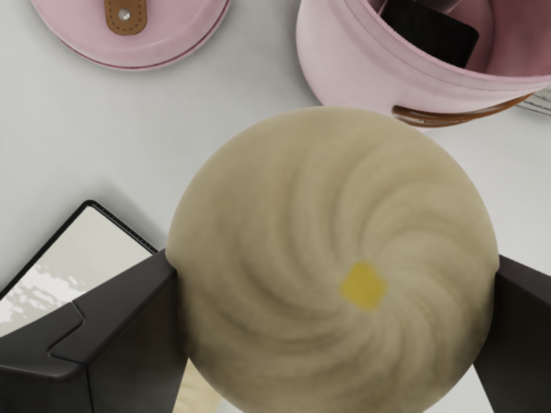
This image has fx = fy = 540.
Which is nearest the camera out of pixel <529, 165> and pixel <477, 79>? pixel <477, 79>
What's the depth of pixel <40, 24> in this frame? 11.6 inches
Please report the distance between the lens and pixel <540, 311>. 3.1 inches
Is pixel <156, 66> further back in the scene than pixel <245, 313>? yes
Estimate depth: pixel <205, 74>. 11.6 inches
